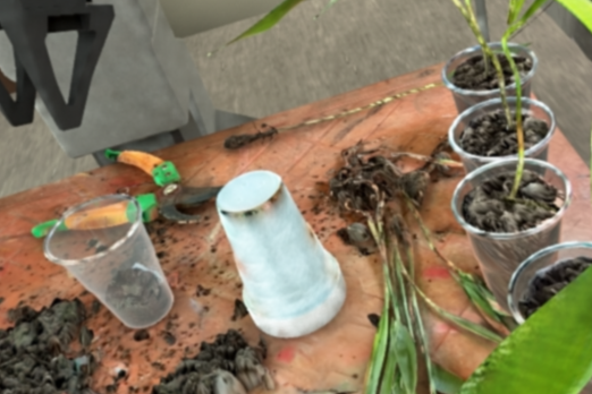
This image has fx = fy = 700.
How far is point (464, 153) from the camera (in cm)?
46.9
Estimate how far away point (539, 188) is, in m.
0.436
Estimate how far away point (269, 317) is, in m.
0.494
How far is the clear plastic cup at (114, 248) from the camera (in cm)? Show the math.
Physical span ≈ 10.1 cm
Edge pixels: (70, 210), (173, 298)
Apparent span = sqrt((173 - 70)^2 + (298 - 210)^2) = 135 px
Distance from the camera = focal length * physical span / apparent span = 700 * 10.1 / 135 = 52.4 cm
